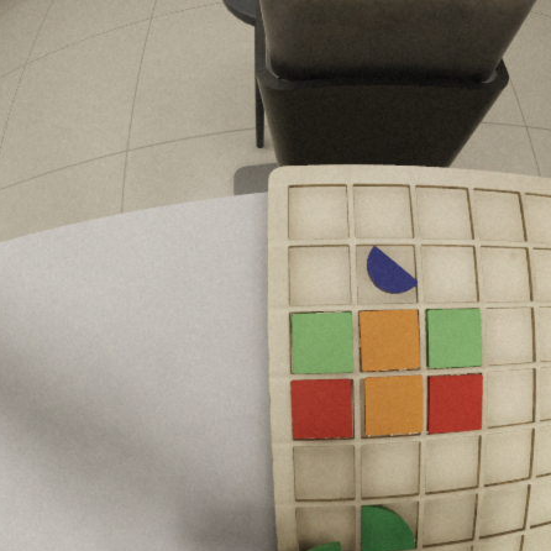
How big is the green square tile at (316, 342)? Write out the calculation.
Physical size: about 2.6 cm
Opposite edges: (292, 343), (353, 342)
Size in pixels = sqrt((353 - 292)^2 + (343 - 342)^2) = 61 px
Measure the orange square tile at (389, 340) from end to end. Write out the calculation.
Physical size: about 2.5 cm
Opposite edges: (387, 310), (391, 369)
Size in pixels = sqrt((391 - 387)^2 + (369 - 310)^2) = 59 px
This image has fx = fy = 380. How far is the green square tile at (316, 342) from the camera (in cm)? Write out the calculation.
Depth = focal length * physical size / size in pixels = 380 * 2.6 / 61 = 16.2 cm
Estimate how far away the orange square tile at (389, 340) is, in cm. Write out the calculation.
Depth = focal length * physical size / size in pixels = 380 * 2.5 / 59 = 16.1 cm
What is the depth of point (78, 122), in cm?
95.5
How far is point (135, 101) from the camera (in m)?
0.959
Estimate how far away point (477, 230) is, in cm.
16.7
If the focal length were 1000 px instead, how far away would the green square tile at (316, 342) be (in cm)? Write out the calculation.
Depth = focal length * physical size / size in pixels = 1000 * 2.6 / 61 = 42.6 cm
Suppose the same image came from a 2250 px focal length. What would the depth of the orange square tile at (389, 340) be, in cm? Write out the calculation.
Depth = focal length * physical size / size in pixels = 2250 * 2.5 / 59 = 95.3 cm
